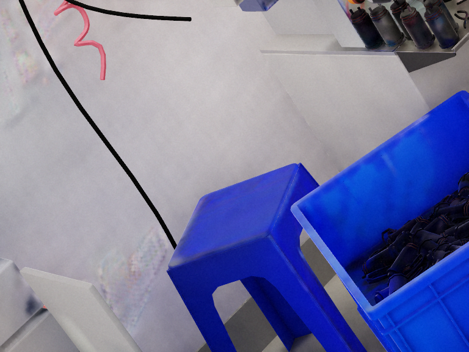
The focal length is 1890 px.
Input: Does the grey cylinder located at (383, 26) fit in 0.059 meters of space side to side?
Output: yes
Input: How long is the dark cylinder located at (419, 24)? Round it.
Output: 0.1 meters
Input: Before I pick it up, is the dark cylinder located at (419, 24) wider than 0.06 meters?
Output: no
Input: depth from camera for the blue plastic stool located at (242, 220)
Round it.
Output: 4.3 meters
